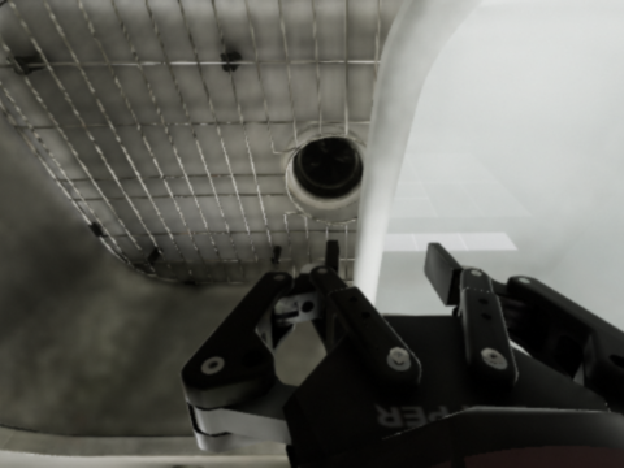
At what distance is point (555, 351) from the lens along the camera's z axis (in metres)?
0.092

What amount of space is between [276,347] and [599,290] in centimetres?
38.6

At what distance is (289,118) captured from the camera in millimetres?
308

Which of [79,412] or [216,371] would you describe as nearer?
[216,371]

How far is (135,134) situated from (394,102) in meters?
0.340

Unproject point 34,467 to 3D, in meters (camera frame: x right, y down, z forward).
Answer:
(-0.319, 0.273, 0.357)

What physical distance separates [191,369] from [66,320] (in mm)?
423

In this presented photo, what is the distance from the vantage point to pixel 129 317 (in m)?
0.427

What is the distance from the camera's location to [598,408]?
0.193 ft

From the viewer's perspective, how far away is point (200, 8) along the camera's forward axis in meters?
0.250

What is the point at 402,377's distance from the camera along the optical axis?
6.3 centimetres

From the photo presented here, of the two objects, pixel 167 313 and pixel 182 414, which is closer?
pixel 182 414

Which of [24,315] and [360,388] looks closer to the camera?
[360,388]

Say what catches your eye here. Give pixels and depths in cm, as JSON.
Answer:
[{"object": "sink bottom grid", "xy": [33, 60], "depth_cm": 28.3}]

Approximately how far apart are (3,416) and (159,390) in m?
0.136

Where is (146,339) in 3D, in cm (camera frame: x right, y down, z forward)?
(-22.7, 14.9, 40.9)

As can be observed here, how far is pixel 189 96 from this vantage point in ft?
1.000

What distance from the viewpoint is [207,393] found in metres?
0.070
